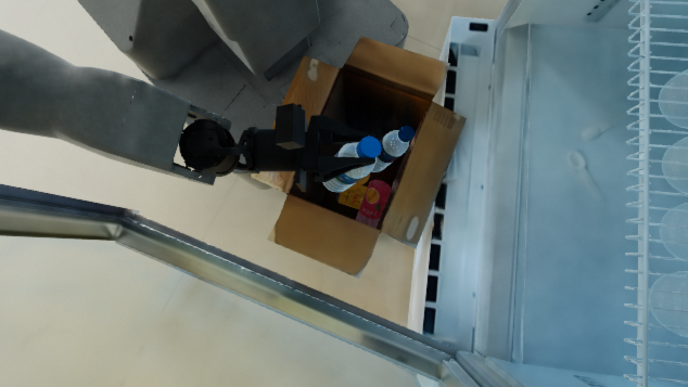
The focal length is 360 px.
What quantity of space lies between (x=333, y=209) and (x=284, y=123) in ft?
1.888

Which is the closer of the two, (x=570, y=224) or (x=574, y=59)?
(x=570, y=224)

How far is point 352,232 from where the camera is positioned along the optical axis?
0.560 m

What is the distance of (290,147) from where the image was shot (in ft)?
1.306

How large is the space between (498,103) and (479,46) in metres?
0.123

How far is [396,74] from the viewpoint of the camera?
1.998ft

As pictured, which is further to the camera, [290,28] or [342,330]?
[290,28]

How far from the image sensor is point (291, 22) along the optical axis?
2.060 feet

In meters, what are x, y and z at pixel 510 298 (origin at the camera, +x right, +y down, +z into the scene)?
(0.244, 0.154, 0.524)

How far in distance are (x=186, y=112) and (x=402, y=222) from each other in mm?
347

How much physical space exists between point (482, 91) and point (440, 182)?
18.4cm

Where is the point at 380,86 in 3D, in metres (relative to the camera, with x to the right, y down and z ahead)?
(0.061, -0.181, 0.607)

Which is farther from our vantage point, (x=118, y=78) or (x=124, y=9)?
(x=124, y=9)

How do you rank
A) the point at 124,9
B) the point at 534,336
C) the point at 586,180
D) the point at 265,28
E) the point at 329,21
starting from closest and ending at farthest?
the point at 534,336 → the point at 586,180 → the point at 265,28 → the point at 124,9 → the point at 329,21

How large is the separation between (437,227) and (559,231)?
173 millimetres

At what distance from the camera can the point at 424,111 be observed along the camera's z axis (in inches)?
24.87

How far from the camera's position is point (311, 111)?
594 millimetres

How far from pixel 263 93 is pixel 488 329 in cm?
60.6

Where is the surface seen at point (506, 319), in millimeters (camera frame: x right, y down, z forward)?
(237, 184, 522)

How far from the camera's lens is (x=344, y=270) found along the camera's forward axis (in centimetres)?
55.1

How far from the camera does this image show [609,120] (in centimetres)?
55.9

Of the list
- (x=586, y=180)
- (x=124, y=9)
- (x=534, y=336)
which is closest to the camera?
(x=534, y=336)

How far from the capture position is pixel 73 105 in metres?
0.374
